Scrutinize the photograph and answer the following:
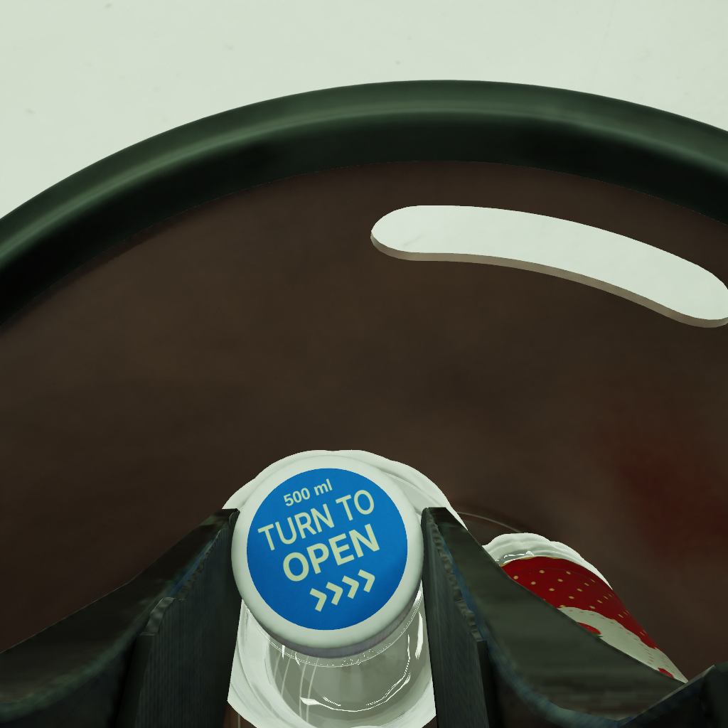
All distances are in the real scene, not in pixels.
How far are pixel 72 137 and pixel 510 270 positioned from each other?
13.19 inches

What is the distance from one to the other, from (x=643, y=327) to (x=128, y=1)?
0.394 metres

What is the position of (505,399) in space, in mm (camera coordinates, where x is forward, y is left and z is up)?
(239, -39, -10)

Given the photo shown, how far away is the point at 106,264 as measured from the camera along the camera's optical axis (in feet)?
0.477

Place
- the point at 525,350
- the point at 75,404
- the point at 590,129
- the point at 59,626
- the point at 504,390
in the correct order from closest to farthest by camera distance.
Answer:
the point at 59,626
the point at 590,129
the point at 75,404
the point at 525,350
the point at 504,390

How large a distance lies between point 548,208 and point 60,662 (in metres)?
0.108

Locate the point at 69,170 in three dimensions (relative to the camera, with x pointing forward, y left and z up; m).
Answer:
(0.435, 0.148, 0.097)

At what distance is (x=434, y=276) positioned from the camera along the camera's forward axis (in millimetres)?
180

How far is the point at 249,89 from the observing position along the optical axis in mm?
442

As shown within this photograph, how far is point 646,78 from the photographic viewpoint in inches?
16.74

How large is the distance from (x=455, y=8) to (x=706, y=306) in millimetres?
200

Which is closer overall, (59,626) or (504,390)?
(59,626)

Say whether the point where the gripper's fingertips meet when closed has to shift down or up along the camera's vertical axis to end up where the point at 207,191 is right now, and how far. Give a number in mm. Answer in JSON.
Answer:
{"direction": "up", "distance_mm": 50}

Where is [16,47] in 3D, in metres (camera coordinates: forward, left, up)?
(0.463, 0.186, 0.170)

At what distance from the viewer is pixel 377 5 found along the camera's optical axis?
1.487 ft

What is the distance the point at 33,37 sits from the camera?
1.525 feet

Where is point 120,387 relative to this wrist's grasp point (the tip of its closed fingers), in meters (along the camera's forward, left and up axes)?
(0.035, 0.044, 0.018)

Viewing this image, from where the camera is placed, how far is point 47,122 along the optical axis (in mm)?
445

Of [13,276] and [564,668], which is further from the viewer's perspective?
[13,276]

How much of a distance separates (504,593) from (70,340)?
3.67 inches

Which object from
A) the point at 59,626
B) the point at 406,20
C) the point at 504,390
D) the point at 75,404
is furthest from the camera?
the point at 406,20

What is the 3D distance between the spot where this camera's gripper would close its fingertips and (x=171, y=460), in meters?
0.085

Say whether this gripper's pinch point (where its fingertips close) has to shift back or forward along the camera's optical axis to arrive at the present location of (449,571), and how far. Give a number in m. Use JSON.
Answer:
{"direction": "back", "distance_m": 0.031}

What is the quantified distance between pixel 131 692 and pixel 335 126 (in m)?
0.084

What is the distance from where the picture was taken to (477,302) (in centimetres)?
18.9

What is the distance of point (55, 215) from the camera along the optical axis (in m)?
0.128

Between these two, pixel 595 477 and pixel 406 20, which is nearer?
pixel 595 477
